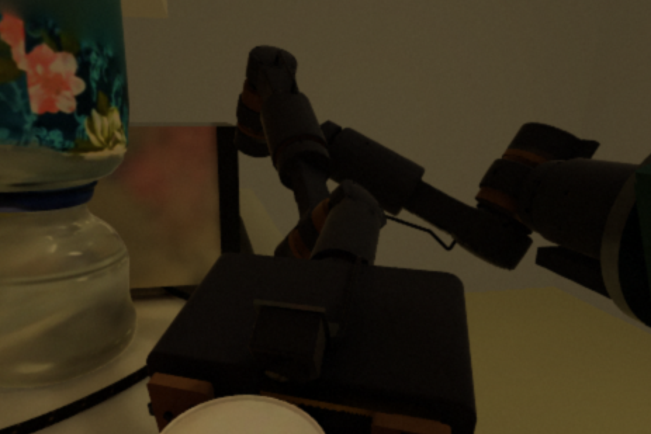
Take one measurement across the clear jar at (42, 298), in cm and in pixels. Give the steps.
Actual size ≈ 26.0 cm
Edge pixels: (29, 191), (54, 383)
Size in pixels = √((54 - 29)² + (383 - 191)²) = 194 px
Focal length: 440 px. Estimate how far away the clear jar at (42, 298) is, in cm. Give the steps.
Depth = focal length · actual size / size in pixels = 440 · 26.0 / 194 = 59.0 cm
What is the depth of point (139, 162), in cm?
82.0
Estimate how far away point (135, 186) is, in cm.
83.0
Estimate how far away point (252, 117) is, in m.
0.605
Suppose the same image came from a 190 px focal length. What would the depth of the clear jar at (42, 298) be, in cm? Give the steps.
Depth = focal length · actual size / size in pixels = 190 · 26.0 / 194 = 25.5 cm
